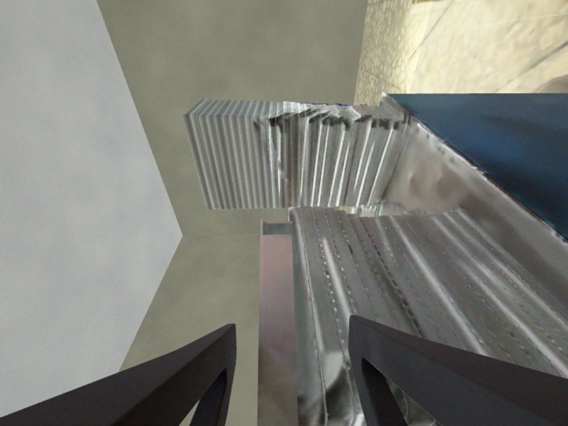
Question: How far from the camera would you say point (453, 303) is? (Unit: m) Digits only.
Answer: 0.171

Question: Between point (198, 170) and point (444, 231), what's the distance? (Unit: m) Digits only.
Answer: 0.386

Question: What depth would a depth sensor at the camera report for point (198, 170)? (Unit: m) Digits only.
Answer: 0.448

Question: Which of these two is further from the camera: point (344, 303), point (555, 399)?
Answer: point (344, 303)

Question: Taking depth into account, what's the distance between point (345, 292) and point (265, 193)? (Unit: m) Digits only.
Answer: 0.338

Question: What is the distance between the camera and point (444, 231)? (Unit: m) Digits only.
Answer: 0.241

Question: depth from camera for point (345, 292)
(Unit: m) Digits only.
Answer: 0.162

